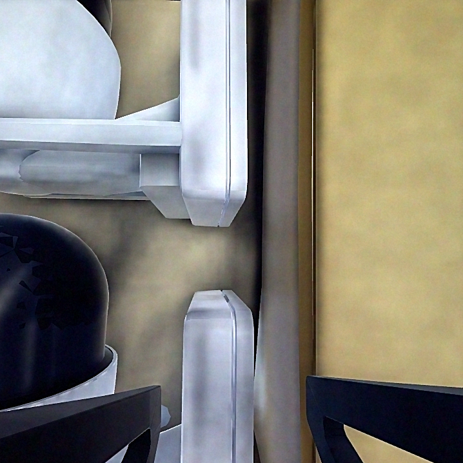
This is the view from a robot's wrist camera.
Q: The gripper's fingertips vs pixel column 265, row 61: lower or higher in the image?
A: lower
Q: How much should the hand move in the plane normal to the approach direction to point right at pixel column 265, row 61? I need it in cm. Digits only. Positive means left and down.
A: (-3.3, -19.9)
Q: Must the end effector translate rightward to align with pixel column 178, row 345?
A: no
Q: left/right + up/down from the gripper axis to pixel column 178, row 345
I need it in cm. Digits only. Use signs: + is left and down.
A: (3.5, 2.1)
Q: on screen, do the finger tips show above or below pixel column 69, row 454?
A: above
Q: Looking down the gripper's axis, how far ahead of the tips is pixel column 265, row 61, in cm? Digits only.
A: 11.3
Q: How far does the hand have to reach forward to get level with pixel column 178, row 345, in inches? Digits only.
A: 4.7
